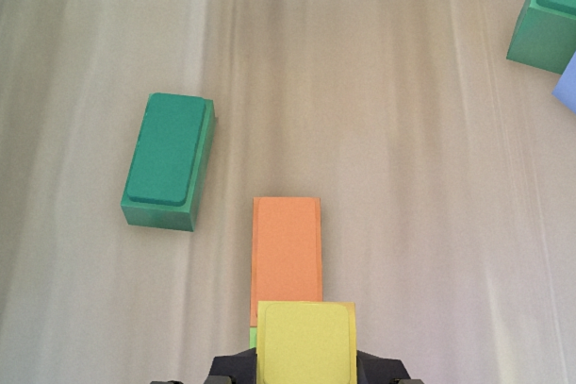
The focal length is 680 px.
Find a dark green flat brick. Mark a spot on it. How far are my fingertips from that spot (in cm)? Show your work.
Where the fingertips would meet: pixel (303, 352), depth ≈ 23.7 cm
Dark green flat brick: pixel (160, 154), depth ≈ 31.0 cm
Forward = object depth - fingertip depth = 31.0 - 23.7 = 7.3 cm
Right of the fingertips ≈ -6.4 cm
Down from the fingertips ≈ -7.7 cm
Straight-line distance = √(forward² + right² + down²) = √(7.3² + (-6.4)² + (-7.7)²) = 12.4 cm
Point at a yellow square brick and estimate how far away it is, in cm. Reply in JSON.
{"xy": [322, 373], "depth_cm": 20.4}
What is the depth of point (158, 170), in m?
0.31
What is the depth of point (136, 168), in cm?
30.7
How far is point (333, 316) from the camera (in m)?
0.21
